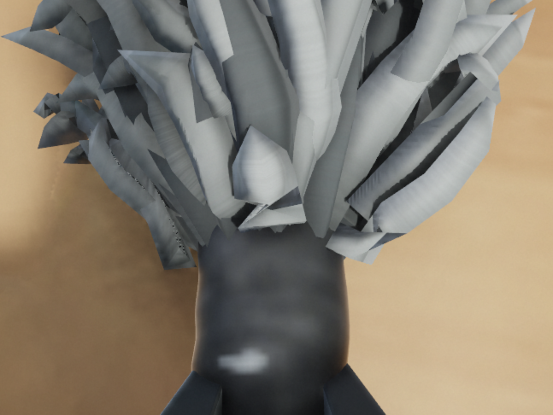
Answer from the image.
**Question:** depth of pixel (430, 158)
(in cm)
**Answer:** 9.3 cm.

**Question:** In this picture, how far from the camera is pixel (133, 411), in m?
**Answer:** 0.181 m.

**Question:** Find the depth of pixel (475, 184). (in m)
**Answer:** 0.205 m.

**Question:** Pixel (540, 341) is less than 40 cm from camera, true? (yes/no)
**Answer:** Yes.

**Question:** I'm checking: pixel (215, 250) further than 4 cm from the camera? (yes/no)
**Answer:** Yes.

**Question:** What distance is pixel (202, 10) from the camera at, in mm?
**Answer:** 81 mm.

